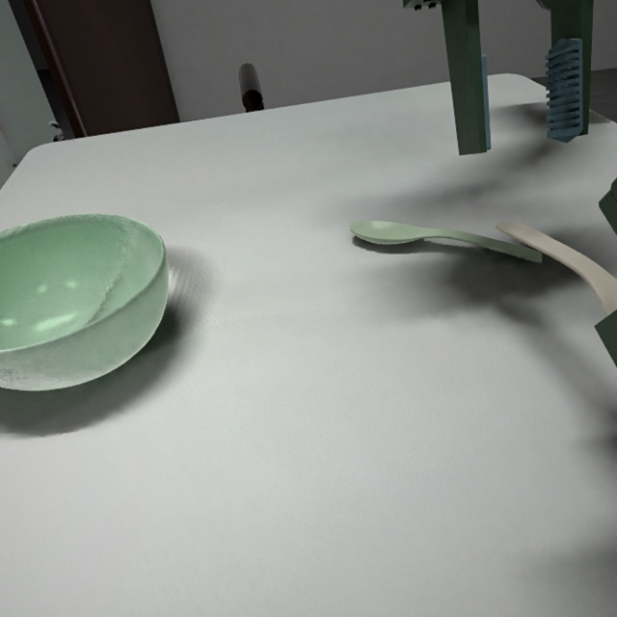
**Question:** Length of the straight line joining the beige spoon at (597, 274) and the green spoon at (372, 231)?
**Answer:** 21.2 cm

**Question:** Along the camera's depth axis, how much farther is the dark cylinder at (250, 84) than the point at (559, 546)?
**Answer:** 90.4 cm

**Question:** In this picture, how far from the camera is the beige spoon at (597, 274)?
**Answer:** 24.0 cm

